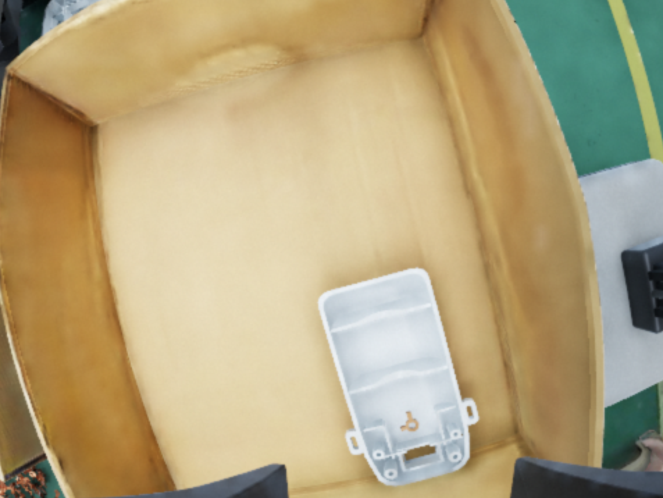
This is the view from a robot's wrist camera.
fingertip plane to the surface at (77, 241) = 2.9 inches
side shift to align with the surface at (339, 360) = left by 0.7 inches
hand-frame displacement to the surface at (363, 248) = left by 0.4 inches; up by 2.0 inches; forward by 3.5 inches
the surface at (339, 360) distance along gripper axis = 3.1 inches
